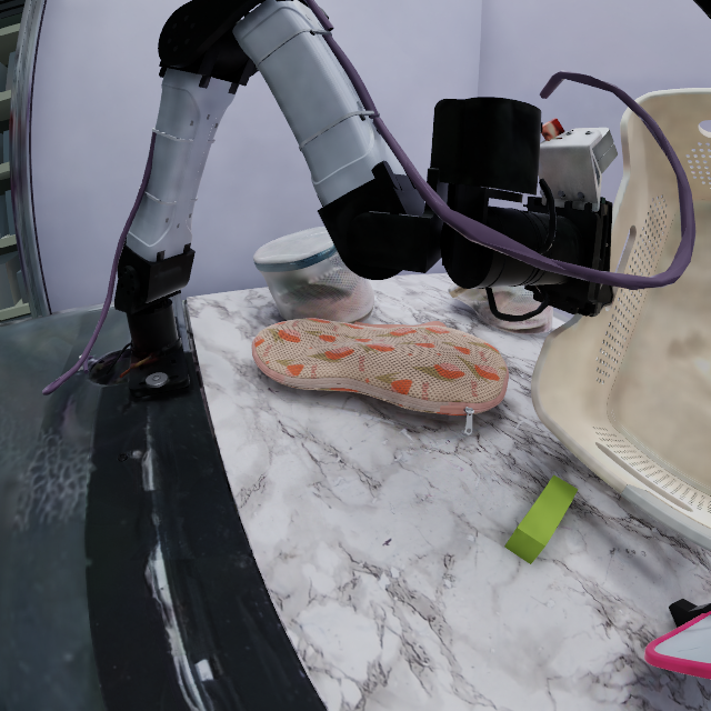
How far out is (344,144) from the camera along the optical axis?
211mm

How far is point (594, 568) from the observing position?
20.6cm

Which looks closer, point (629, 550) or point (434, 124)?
point (434, 124)

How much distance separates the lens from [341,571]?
0.215 m

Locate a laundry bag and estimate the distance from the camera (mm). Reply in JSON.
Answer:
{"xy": [326, 361], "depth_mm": 387}

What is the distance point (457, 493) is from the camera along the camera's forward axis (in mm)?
283

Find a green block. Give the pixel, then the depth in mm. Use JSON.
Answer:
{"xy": [541, 518], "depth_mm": 227}

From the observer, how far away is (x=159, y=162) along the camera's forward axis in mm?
275

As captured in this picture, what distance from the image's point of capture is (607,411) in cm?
37.8

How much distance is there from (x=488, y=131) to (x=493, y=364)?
26.7 centimetres

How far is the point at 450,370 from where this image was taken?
360 millimetres

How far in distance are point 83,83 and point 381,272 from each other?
69.6cm

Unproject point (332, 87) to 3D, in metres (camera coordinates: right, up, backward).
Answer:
(-0.015, 0.183, -0.198)

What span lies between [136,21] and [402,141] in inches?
25.75

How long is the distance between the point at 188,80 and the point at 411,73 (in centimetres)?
68.0

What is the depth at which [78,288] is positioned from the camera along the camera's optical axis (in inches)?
22.25

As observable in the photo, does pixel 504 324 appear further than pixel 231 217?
No

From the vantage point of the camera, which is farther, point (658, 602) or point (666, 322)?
point (666, 322)

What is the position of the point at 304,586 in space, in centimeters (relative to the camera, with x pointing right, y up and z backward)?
(-3.3, -15.2, -20.2)
